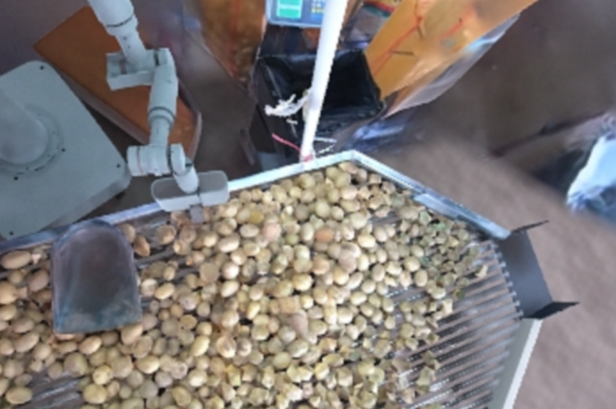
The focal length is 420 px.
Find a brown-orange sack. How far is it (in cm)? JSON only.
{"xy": [239, 22], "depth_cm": 167.3}
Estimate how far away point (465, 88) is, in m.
2.410
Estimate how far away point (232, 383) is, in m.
0.999
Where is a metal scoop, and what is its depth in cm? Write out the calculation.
Position in the image: (77, 280)
Endpoints: (85, 220), (99, 330)
Size in the image = √((99 - 85)² + (330 - 220)²) = 111 px
True size ≈ 25.4 cm
Depth = focal length · true size / size in the image = 420 · 25.4 / 111 = 96.1 cm
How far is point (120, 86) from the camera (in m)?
0.946
